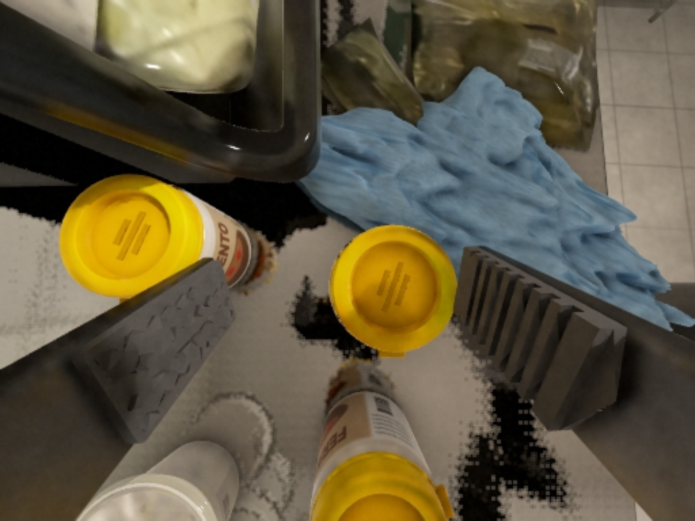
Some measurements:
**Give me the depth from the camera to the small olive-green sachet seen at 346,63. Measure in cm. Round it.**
16

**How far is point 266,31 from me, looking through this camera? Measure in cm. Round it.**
12

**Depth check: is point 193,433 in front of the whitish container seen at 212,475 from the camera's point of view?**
no

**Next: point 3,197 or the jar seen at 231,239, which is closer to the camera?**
jar seen at 231,239

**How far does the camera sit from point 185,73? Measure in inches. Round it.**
4

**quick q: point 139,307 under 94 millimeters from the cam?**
yes

